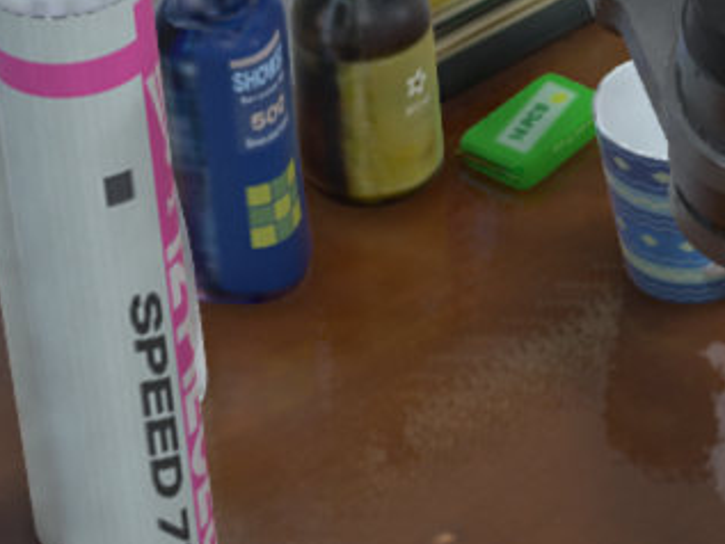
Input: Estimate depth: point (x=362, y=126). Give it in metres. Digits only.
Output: 1.95
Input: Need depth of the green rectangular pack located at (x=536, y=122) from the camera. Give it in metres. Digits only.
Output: 2.01
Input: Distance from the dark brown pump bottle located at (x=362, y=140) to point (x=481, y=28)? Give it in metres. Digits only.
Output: 0.14
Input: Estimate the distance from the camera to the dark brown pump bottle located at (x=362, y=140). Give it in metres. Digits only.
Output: 1.95
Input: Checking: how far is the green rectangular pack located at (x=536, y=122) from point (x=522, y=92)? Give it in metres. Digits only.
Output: 0.03
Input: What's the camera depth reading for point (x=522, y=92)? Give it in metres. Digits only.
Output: 2.03
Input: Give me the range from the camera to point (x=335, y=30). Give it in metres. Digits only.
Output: 1.92
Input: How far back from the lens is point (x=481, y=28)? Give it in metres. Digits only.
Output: 2.06
